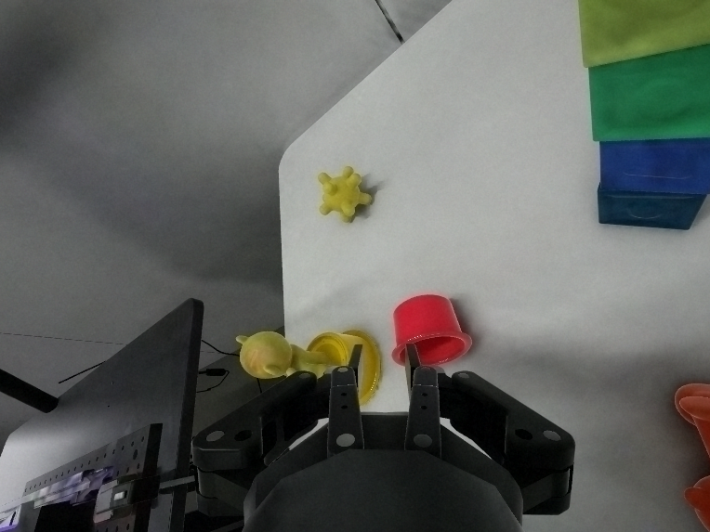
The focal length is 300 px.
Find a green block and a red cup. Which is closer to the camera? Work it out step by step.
Green block: at (689, 82), depth ≈ 12.1 cm
Red cup: at (413, 318), depth ≈ 25.2 cm
Depths: 12.1 < 25.2
Closer: green block
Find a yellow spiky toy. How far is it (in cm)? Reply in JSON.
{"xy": [340, 200], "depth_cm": 38.6}
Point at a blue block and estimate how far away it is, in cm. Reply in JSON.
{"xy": [667, 165], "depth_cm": 16.5}
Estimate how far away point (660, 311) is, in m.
0.21
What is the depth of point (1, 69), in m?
0.42
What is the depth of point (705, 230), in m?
0.21
